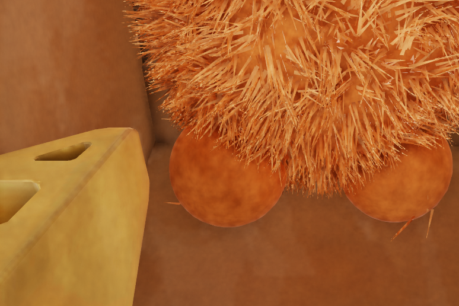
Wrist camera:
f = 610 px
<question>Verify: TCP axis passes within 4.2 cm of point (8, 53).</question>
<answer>No.</answer>
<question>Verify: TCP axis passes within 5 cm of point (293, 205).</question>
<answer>No.</answer>
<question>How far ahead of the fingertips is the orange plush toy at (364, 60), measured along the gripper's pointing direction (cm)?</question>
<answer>2.9 cm.</answer>
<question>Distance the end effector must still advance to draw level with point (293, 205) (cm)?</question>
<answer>6.0 cm.</answer>
